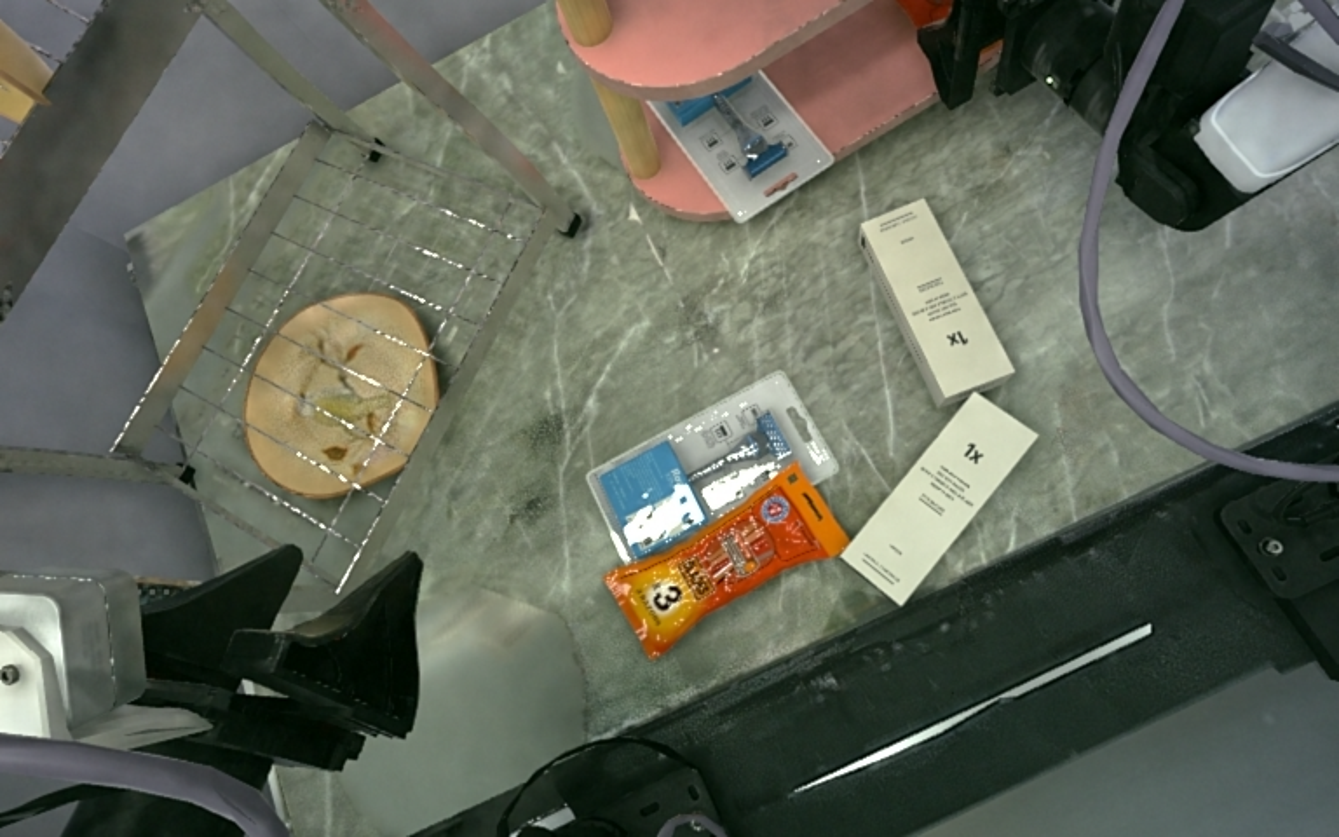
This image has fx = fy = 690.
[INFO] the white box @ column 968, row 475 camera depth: 52 centimetres
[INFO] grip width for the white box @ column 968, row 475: 6 centimetres
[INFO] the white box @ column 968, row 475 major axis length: 17 centimetres
